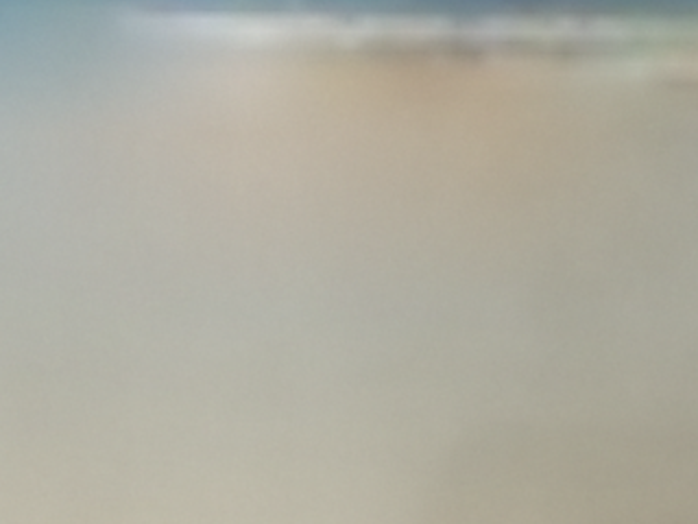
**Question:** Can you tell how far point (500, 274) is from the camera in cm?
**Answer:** 83.4 cm

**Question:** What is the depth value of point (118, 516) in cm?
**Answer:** 84.0 cm

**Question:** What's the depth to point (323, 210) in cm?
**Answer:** 83.2 cm

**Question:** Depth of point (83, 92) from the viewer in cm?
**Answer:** 82.8 cm

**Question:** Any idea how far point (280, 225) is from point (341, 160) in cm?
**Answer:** 4.1 cm

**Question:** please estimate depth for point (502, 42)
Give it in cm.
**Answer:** 82.7 cm

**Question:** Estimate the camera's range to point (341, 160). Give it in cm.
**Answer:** 83.0 cm

